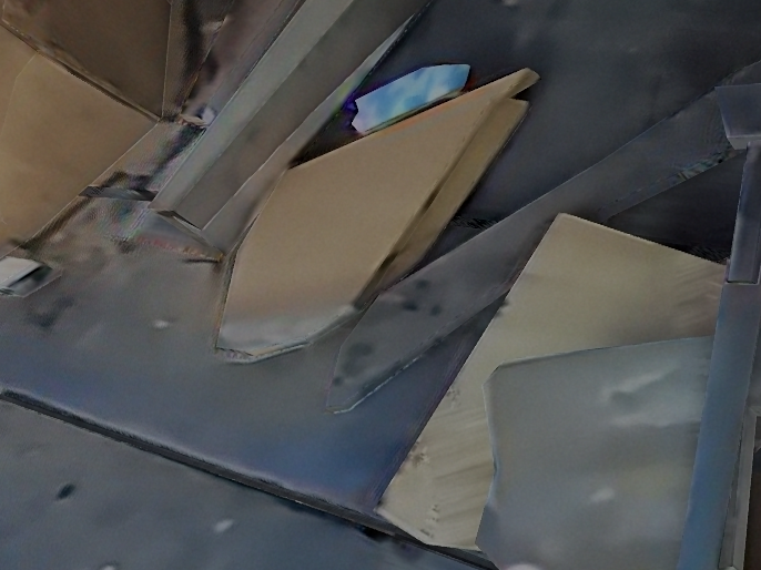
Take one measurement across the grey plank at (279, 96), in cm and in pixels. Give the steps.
Real span ≈ 6.7 cm
Edge pixels: (250, 73), (322, 131)
Span in pixels = √((322 − 250)² + (131 − 73)²) = 92 px
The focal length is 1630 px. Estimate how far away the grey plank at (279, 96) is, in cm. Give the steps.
Depth = focal length × real span ÷ span in pixels = 1630 × 6.7 ÷ 92 = 118.7 cm
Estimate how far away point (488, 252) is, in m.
1.04
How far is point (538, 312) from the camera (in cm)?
97.4
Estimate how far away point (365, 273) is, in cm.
109.6
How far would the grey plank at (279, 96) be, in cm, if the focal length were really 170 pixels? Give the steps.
Depth = focal length × real span ÷ span in pixels = 170 × 6.7 ÷ 92 = 12.4 cm
